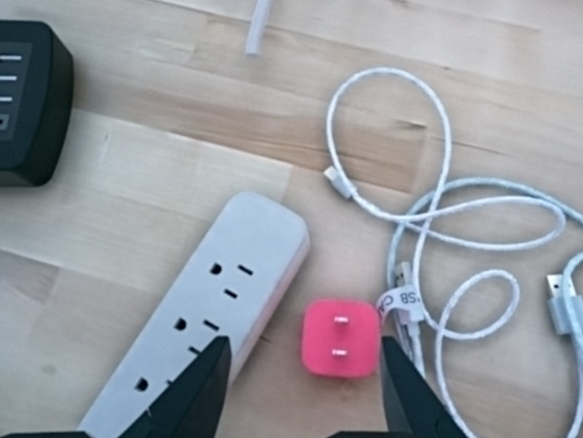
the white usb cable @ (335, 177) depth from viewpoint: 24 cm
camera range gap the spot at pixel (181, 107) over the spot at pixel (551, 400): 7 cm
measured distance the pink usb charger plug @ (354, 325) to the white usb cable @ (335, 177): 9 cm
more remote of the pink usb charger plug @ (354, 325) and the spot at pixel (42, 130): the spot at pixel (42, 130)
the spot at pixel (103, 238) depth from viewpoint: 25 cm
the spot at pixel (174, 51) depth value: 29 cm
